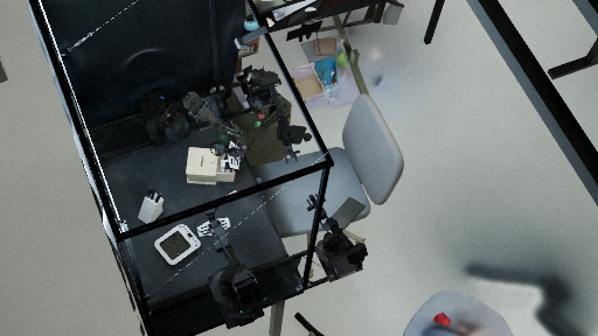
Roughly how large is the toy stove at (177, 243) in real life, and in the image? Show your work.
True size ≈ 18.2 cm
Endpoints: (162, 255), (192, 233)
Size in pixels = sqrt((192 - 162)^2 + (255 - 233)^2) = 37 px
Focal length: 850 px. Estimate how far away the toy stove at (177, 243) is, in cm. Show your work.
Distance = focal length * true size / size in pixels = 850 * 18.2 / 37 = 418.1 cm
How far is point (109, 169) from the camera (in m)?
4.287
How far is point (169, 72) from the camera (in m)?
4.301
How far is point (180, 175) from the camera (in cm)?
429.5
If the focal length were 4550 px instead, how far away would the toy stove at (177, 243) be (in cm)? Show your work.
Distance = focal length * true size / size in pixels = 4550 * 18.2 / 37 = 2238.1 cm
